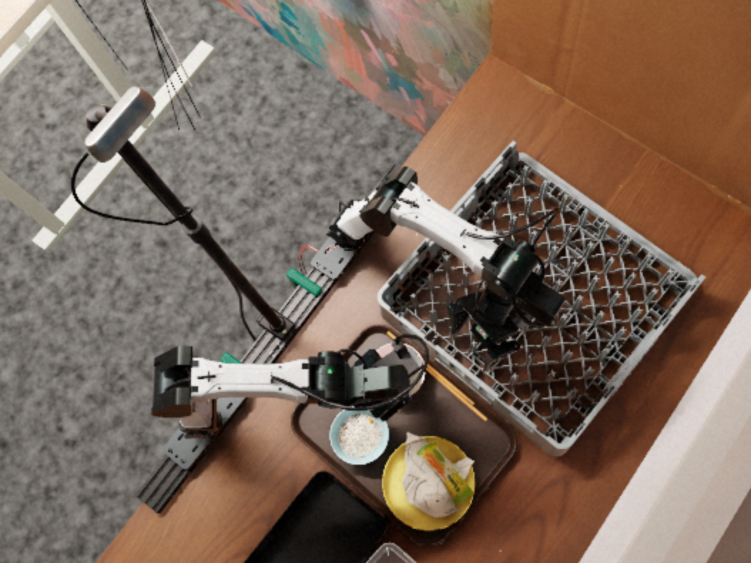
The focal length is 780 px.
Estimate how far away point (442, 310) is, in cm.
168.7
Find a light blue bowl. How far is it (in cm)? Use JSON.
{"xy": [365, 461], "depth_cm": 158.3}
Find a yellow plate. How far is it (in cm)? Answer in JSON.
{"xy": [418, 516], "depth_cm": 156.0}
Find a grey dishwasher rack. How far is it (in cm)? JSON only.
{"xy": [522, 422], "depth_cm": 154.7}
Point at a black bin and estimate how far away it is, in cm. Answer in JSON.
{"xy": [332, 512], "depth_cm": 157.8}
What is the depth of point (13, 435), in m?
2.446
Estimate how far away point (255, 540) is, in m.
1.574
